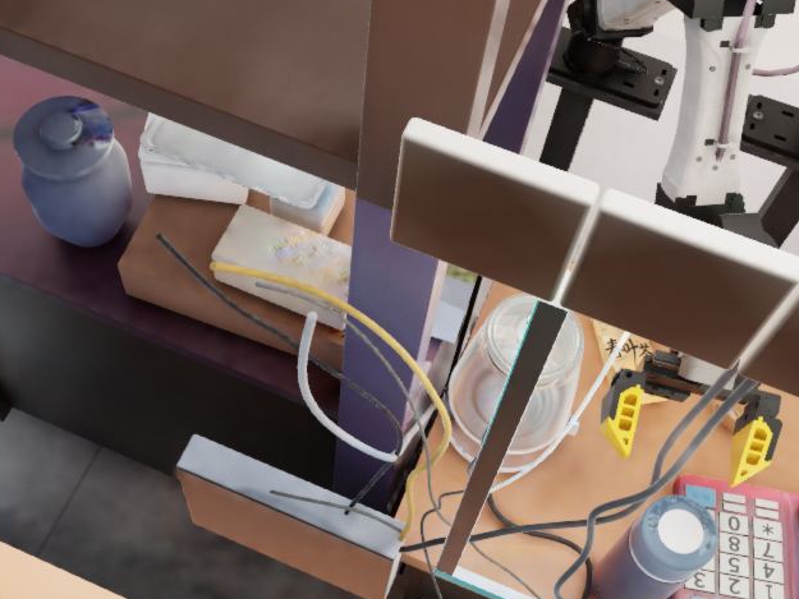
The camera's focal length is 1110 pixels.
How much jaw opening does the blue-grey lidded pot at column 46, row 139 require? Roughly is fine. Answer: 0.10 m
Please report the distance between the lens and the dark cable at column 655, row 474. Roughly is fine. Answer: 0.76 m
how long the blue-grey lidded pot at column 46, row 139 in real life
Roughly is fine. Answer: 0.15 m
